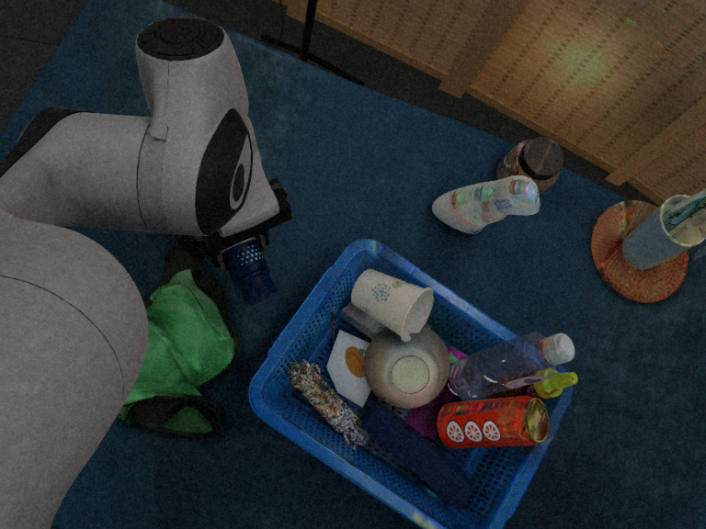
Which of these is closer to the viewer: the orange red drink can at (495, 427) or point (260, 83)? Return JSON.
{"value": "orange red drink can at (495, 427)"}
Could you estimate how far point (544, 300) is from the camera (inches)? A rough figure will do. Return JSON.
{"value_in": 39}
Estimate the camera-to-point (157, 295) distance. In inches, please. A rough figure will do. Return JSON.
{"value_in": 35}
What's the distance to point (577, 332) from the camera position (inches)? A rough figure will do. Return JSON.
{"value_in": 39}
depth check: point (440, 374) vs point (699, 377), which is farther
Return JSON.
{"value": "point (699, 377)"}
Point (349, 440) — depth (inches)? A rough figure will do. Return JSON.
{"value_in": 35}
